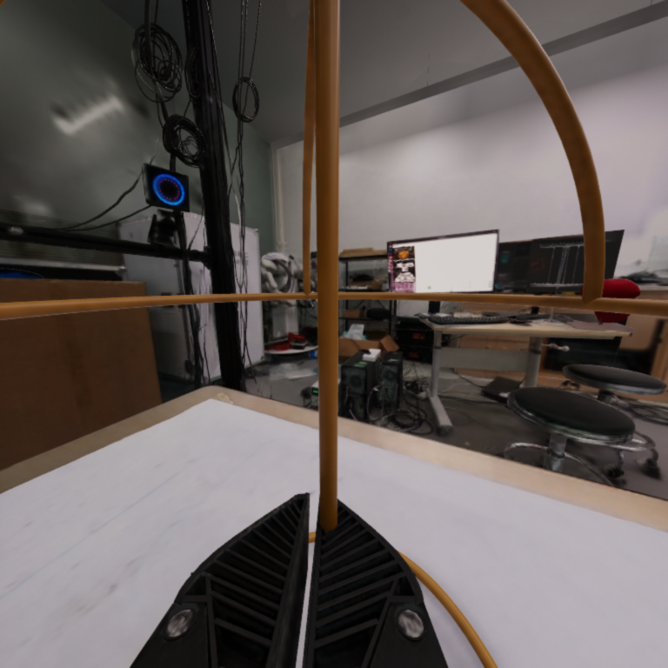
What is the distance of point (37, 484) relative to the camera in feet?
0.77

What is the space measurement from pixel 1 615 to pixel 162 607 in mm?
96

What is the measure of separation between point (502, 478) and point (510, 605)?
15.1 centimetres

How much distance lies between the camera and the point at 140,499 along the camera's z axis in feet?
0.71

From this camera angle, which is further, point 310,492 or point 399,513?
point 310,492

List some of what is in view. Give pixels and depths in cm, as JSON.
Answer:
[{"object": "brown wire hat stand", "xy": [327, 258], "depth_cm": 5.4}]

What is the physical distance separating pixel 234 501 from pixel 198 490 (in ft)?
0.14

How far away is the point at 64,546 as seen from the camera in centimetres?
17.8

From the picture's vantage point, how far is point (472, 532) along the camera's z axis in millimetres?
184

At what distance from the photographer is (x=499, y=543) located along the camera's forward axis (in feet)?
0.58

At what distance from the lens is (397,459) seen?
0.864 ft

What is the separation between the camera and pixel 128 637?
0.13m

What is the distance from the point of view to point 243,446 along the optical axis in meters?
0.29

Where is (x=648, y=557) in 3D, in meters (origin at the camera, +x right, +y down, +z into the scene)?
(0.227, 0.161, 0.166)

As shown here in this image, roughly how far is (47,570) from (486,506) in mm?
342

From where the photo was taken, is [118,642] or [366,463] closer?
[118,642]

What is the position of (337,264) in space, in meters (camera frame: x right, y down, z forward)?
(0.001, -0.017, 0.055)

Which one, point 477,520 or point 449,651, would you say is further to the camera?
point 477,520
